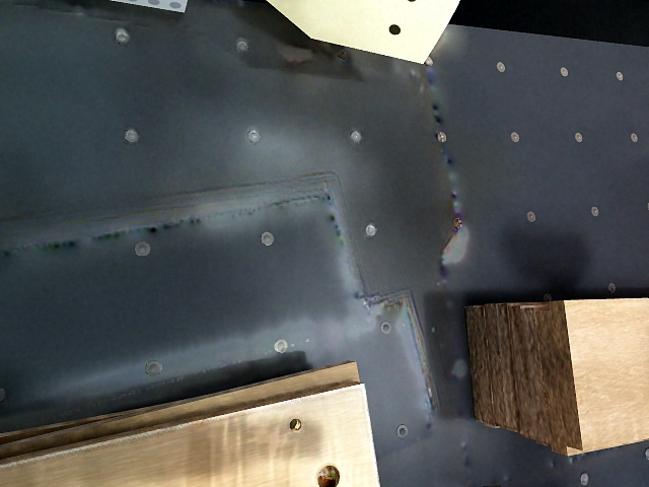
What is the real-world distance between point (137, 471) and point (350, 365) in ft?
0.416

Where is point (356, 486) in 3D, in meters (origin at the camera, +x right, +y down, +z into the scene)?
(0.018, 0.136, 0.262)

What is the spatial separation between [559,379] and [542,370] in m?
0.014

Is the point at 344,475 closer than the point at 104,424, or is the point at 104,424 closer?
the point at 104,424

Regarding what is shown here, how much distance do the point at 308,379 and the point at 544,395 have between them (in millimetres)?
157

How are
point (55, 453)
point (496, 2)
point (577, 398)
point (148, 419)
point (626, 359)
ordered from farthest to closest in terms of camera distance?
point (496, 2) → point (626, 359) → point (577, 398) → point (148, 419) → point (55, 453)

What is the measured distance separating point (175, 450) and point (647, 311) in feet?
1.022

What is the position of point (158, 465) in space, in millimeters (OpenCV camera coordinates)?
(-81, 108, 228)

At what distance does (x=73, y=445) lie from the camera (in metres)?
0.222

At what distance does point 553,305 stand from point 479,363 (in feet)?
0.281

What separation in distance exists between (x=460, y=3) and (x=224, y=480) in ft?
1.446

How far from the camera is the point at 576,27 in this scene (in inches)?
19.61

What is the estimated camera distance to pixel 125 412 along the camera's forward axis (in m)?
0.266

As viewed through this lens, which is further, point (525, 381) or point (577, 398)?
point (525, 381)

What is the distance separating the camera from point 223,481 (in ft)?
0.780

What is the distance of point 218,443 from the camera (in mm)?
240

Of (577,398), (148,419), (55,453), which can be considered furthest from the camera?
(577,398)

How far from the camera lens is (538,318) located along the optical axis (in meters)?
0.312

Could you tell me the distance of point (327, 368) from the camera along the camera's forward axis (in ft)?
0.921

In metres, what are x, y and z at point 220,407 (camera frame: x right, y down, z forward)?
(-0.057, 0.089, 0.255)

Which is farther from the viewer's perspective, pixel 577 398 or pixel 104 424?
pixel 577 398

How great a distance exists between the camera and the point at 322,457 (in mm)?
258

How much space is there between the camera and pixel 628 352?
1.005 feet
